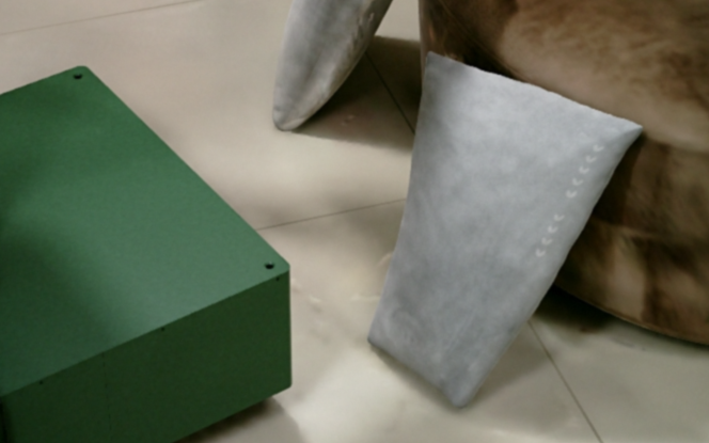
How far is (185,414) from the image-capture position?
7.647 ft

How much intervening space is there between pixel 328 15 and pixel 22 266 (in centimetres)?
69.5

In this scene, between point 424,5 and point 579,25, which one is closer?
point 579,25

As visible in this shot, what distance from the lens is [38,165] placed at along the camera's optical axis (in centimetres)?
245.4

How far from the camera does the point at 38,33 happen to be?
3121mm

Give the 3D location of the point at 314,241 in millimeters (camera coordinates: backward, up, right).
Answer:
(-2724, -28, -56)

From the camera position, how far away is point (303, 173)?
9.329ft

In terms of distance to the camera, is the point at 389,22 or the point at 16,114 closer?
the point at 16,114

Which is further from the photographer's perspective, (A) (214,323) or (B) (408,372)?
(B) (408,372)

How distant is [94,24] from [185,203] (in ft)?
2.717

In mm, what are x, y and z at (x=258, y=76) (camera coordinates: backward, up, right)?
(-3033, 224, -148)

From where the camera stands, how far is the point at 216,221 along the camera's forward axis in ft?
7.780

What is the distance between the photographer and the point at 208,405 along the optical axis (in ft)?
7.699

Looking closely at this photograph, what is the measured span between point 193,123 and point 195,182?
51.7 cm

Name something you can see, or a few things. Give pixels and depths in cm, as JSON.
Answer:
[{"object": "light grey pillow", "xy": [314, 26], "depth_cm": 281.6}]

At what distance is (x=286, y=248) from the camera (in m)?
2.712

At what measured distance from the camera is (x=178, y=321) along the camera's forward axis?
7.340 ft

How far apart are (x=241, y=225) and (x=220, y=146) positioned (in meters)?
0.543
